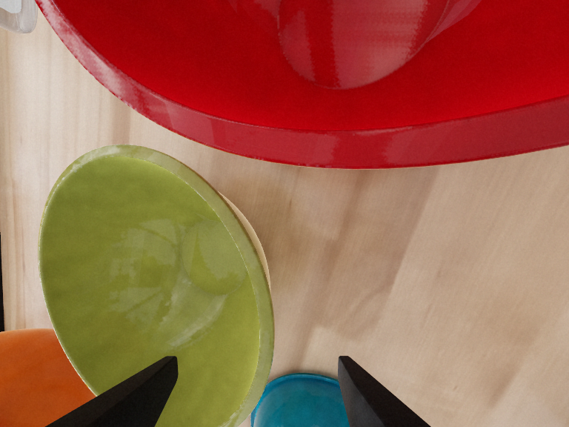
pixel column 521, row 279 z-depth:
11.8 centimetres
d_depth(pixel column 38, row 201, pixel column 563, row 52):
20.0 centimetres
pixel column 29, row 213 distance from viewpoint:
27.1 centimetres
